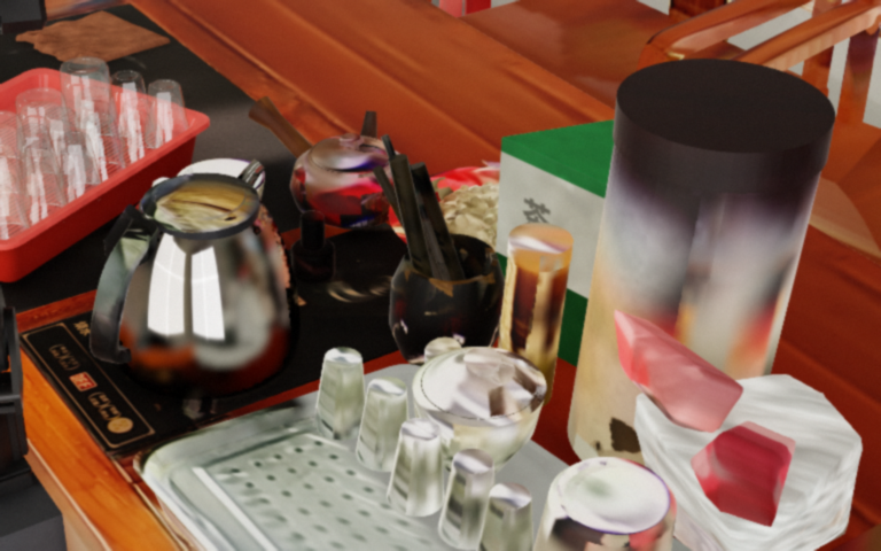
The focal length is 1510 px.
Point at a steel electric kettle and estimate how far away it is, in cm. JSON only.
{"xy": [238, 296], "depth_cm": 117.5}
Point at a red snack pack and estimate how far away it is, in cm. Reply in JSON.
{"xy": [700, 408], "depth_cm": 100.3}
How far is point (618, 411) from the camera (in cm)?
111.1
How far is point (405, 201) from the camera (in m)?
1.202
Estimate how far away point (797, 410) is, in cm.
103.9
